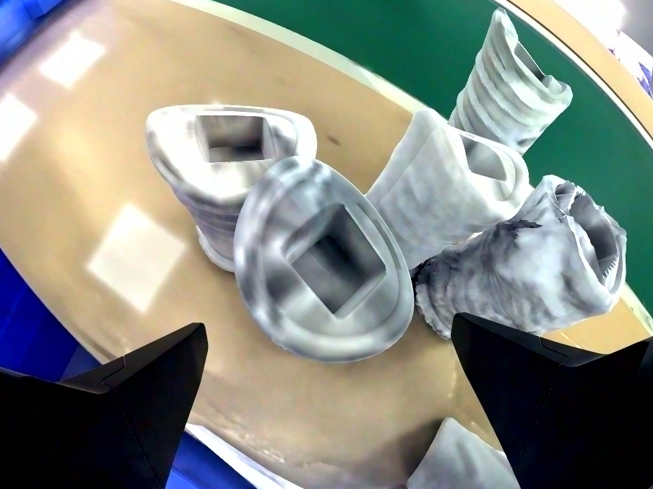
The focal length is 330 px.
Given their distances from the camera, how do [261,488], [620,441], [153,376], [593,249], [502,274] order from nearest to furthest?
[620,441] → [153,376] → [593,249] → [502,274] → [261,488]

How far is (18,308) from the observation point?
0.484 meters

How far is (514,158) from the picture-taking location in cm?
11.9

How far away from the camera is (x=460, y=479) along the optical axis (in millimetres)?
133

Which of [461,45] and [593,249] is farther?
[461,45]

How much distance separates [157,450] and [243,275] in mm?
52

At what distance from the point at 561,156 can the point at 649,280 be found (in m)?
0.240

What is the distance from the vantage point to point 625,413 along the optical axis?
39 millimetres

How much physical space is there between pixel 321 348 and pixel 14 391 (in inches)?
2.77

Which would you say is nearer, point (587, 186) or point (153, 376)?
point (153, 376)

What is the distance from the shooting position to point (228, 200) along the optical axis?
95 millimetres

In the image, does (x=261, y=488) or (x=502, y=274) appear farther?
(x=261, y=488)

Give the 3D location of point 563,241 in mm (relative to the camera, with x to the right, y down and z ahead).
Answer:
(91, -1, 102)

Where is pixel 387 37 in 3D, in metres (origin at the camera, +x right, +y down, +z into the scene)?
(0.072, -0.238, 0.316)

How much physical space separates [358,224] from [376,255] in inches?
0.48

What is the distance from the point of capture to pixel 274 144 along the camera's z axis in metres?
0.107

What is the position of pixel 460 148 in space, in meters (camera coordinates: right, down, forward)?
(0.047, -0.034, 0.104)

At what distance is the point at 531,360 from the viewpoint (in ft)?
0.219

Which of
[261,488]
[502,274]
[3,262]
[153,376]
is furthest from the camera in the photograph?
[3,262]

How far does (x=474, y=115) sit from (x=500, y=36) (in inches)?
1.89

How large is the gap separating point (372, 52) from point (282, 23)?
10.3cm

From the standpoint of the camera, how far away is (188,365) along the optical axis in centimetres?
8.6

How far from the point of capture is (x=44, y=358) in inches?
25.08
